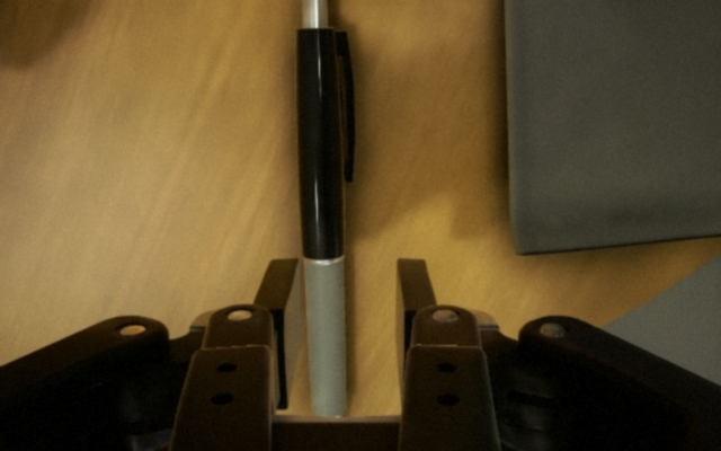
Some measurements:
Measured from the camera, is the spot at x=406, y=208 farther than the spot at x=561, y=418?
yes

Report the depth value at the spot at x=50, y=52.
20.3 centimetres

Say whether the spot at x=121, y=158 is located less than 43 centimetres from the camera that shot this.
yes

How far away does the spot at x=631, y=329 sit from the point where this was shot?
22.8 centimetres

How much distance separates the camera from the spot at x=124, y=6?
20.0 centimetres

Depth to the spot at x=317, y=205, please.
20.3 centimetres

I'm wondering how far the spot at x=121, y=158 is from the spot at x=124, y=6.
4.3 centimetres

